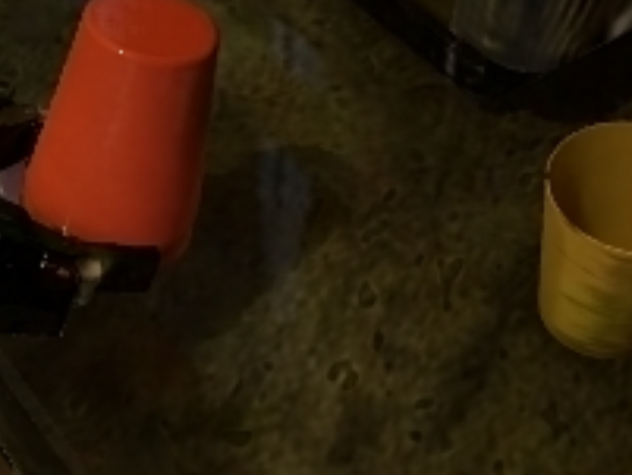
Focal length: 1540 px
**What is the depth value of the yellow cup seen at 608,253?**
64.9 cm, roughly.

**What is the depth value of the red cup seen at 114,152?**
60.9 cm, roughly.

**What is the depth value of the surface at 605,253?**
64.9 cm, roughly.

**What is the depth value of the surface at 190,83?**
60.2 cm, roughly.

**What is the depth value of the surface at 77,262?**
62.0 cm, roughly.

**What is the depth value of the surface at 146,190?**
62.1 cm, roughly.

